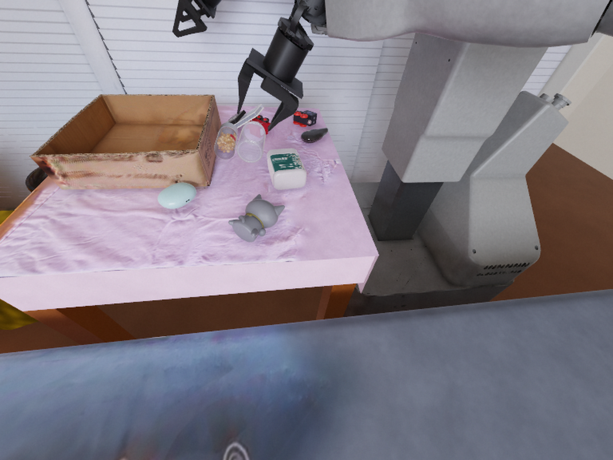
Estimate the depth separation of the white green swab container @ (294, 172) relative to the gray cat figurine @ (247, 231). Tell me briefly. By about 0.091 m.
How far from the black toy train car @ (297, 117) is the clear plastic jar @ (252, 144)? Tell me briefly. Roughly 0.218 m.
Please determine how far apart the brown cardboard box @ (151, 160) and point (153, 158) are. Tell me briefly. About 0.006 m.
What's the range from the camera to the black toy train car @ (297, 117)? Tell me briefly. Roughly 0.647 m.
Which is closest to the camera between the clear plastic jar @ (252, 144) and point (315, 66)? Tell me briefly. Closer: the clear plastic jar @ (252, 144)
